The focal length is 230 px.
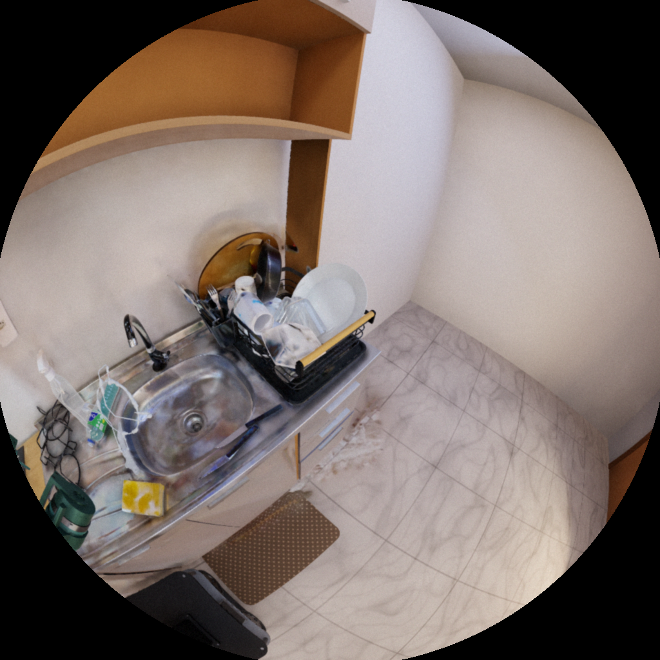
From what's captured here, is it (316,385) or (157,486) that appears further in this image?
(316,385)

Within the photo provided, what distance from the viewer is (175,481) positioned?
0.363 meters

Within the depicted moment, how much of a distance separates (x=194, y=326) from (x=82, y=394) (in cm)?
48.5

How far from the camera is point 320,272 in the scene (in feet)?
2.471

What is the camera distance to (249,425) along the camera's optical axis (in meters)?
0.504

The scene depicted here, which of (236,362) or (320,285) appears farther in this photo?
(320,285)

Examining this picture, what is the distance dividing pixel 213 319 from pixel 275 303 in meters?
0.188

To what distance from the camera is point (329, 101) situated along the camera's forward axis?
0.415 metres

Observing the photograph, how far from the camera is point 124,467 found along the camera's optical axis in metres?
0.338

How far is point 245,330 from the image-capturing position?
0.679 m

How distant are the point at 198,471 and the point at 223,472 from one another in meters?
0.062

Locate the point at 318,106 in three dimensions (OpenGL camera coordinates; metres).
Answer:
(-0.032, 0.634, -0.441)

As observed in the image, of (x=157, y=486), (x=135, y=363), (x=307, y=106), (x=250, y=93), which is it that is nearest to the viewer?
(x=157, y=486)

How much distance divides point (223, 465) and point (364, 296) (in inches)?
22.80

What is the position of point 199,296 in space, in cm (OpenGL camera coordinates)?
(-39.0, 10.1, -61.6)

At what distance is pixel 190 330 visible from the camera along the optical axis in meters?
0.702

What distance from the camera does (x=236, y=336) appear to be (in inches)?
28.45
